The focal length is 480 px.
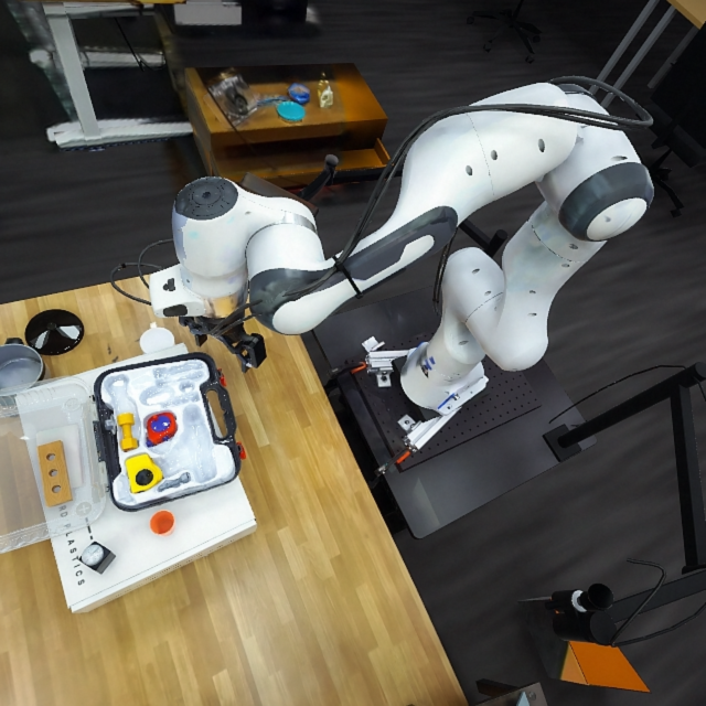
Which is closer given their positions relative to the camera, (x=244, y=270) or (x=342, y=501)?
(x=244, y=270)

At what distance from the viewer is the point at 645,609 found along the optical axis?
66.4 cm

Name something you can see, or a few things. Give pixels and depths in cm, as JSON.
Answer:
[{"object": "white insert", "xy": [124, 395], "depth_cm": 92.9}, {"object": "wooden block", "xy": [46, 451], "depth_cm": 87.0}]

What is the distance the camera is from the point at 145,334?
42.13 inches

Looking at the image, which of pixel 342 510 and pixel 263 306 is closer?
pixel 263 306

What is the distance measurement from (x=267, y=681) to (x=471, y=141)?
0.958 meters

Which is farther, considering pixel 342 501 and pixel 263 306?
pixel 342 501

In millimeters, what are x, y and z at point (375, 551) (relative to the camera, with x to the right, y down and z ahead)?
(49, 430, 1037)

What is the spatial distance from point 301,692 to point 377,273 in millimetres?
810

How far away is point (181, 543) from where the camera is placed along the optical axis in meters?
0.863

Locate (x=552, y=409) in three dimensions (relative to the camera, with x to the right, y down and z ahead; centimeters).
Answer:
(54.6, 15.6, 131.0)

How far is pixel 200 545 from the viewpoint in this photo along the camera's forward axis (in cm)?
86.7

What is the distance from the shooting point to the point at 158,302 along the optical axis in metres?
0.627

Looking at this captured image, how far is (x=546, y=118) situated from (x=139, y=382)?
820mm

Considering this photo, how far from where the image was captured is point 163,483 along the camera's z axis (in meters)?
0.863

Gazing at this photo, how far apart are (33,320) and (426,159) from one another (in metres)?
1.012

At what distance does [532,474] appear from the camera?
1205mm

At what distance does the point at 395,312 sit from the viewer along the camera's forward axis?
1345 millimetres
